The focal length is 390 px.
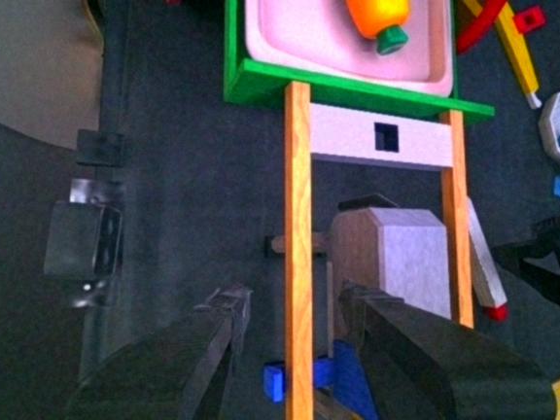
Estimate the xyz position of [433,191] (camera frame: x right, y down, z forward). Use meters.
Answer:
(0.152, -0.019, 0.379)

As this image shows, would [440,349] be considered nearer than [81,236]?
Yes

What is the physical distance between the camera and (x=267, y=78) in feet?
0.641

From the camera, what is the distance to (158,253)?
0.939ft

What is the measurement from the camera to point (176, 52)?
1.001 ft

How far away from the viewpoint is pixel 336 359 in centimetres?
20.3

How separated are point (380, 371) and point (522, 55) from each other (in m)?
0.463

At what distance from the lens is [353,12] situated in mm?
241

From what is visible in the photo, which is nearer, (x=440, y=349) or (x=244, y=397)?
(x=440, y=349)

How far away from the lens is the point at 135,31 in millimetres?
296

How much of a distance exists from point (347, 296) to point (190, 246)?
18.3 cm

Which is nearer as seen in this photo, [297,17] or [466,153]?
[297,17]

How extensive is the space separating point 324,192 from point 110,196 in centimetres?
16.7

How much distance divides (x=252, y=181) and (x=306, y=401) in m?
0.178

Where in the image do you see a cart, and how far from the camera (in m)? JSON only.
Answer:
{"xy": [328, 116], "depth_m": 0.203}

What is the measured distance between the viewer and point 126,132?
0.287 metres

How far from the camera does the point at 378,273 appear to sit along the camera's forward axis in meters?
0.181

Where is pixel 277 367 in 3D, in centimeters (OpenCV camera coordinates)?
(-0.1, 7.7, 19.0)
